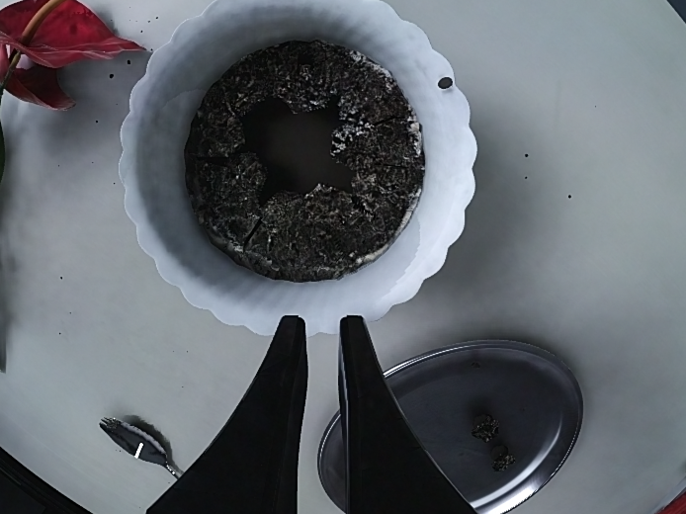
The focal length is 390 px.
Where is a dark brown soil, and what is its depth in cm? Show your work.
Location: (411, 194)
Edge pixels: (253, 271), (355, 51)
Apparent size = √((355 - 253)² + (271 - 51)²) = 242 px
True size ≈ 9.9 cm
Depth = focal length · true size / apparent size = 390 · 9.9 / 242 = 16.0 cm
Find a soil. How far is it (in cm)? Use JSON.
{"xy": [301, 100], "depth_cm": 14.4}
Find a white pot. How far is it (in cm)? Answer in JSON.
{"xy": [149, 205], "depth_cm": 13.1}
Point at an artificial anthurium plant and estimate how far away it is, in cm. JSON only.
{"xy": [31, 75], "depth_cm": 18.6}
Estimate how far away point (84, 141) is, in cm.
20.3
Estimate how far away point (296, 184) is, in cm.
16.8
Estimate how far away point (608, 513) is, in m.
0.298
